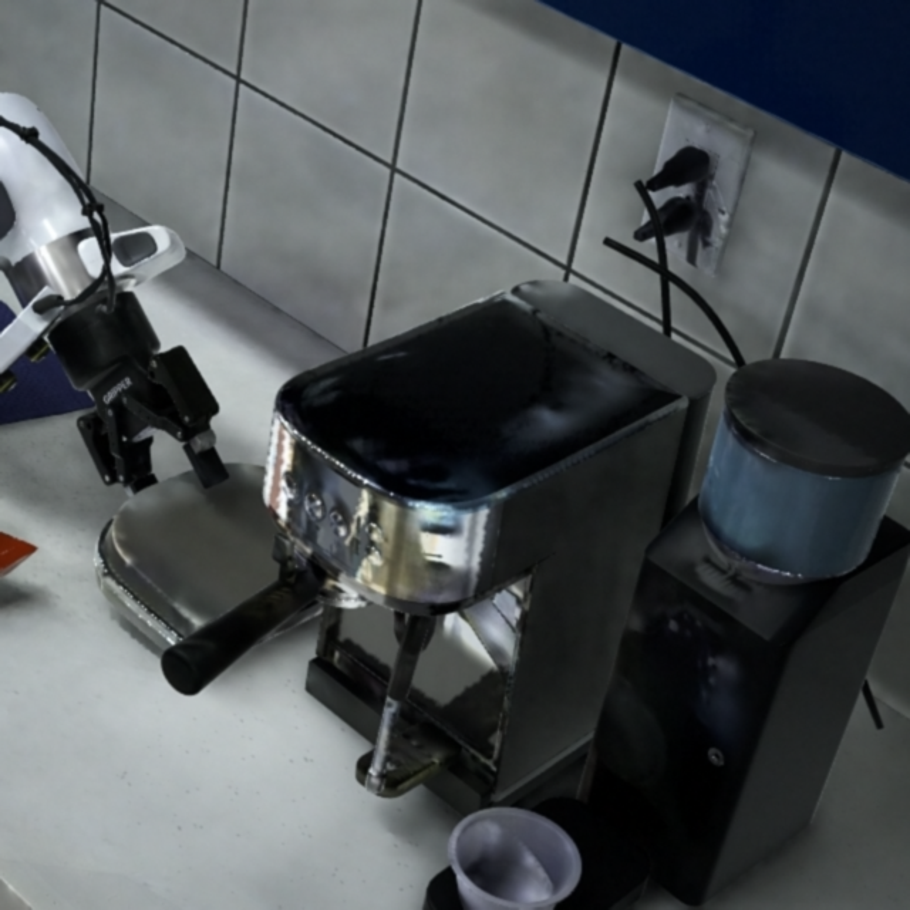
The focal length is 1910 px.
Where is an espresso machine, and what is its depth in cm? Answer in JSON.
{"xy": [488, 482], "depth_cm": 112.2}
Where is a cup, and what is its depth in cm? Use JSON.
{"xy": [504, 860], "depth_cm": 124.9}
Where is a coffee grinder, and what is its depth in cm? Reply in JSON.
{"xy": [745, 573], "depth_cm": 117.2}
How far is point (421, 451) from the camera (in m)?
1.132
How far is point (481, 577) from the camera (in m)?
1.145
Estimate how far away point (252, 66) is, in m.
1.747
